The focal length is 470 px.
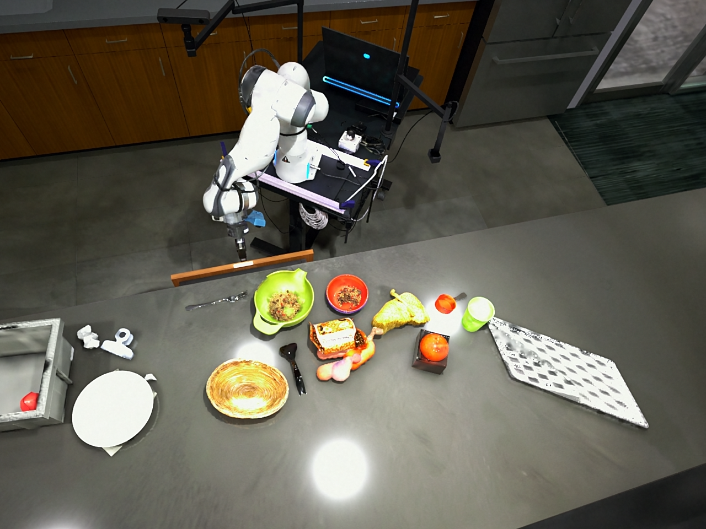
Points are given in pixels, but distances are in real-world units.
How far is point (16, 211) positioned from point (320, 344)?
91.59 inches

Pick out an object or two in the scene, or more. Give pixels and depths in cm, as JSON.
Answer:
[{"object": "black utensil", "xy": [300, 385], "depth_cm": 143.5}, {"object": "green bowl", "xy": [274, 281], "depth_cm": 156.3}, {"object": "box", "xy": [430, 344], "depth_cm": 142.6}, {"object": "wicker basket", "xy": [247, 377], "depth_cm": 142.6}, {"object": "white plate", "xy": [105, 398], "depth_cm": 136.0}]

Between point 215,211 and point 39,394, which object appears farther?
point 215,211

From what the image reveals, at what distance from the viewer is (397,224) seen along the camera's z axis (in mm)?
2936

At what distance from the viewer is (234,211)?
5.124 ft

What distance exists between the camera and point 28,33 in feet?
7.39

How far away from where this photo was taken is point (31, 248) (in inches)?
102.68

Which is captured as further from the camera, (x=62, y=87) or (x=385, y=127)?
(x=62, y=87)

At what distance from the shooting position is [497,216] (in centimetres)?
304.5

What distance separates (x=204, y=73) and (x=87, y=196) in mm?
1029

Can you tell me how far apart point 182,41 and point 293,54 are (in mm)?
611

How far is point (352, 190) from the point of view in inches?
77.41

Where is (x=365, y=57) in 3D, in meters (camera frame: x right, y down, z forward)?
(0.056, -0.892, 2.020)

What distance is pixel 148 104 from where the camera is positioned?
2755 millimetres

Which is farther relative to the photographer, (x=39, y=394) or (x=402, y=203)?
(x=402, y=203)

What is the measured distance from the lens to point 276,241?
2.79 meters

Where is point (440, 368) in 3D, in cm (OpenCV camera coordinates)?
(27.1, 32.2, 145.1)

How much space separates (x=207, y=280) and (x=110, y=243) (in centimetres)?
133.3
